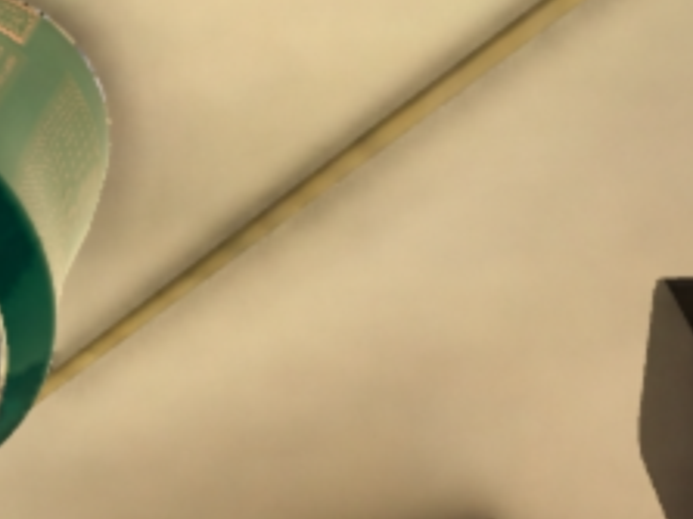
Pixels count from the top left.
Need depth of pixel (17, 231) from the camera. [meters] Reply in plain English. Pixel (17, 231) lies at roughly 0.207 m from the camera.
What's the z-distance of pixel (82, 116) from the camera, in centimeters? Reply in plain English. The z-distance from the camera to pixel (82, 116) is 27.6 cm.
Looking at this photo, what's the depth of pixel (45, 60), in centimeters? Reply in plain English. The distance between the lens and pixel (45, 60) is 27.1 cm.
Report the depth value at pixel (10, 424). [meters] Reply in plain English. The distance from the camera to pixel (10, 424) is 0.217 m.
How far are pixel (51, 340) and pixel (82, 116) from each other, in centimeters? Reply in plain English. Taking depth into account, pixel (51, 340) and pixel (82, 116) are 7.3 cm apart.
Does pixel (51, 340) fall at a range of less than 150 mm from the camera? No
